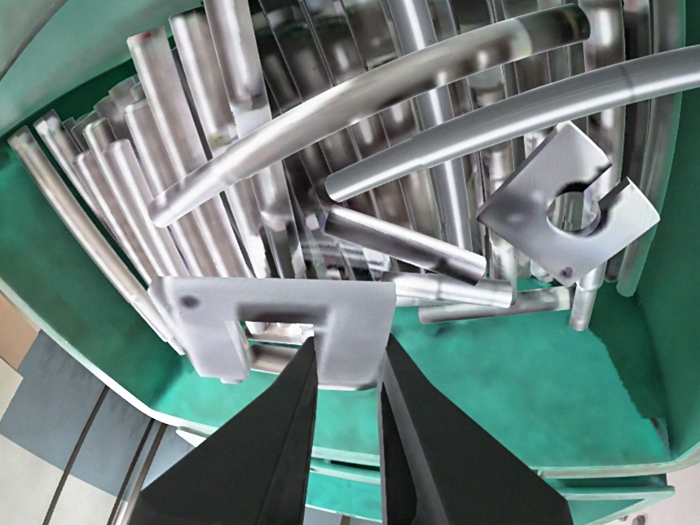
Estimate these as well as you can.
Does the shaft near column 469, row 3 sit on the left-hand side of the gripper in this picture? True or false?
False

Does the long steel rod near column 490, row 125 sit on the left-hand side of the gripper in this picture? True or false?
False

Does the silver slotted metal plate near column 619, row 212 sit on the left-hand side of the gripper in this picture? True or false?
False

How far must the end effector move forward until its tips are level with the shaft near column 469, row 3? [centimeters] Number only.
1.9

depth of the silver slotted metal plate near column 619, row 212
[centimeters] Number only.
9.4

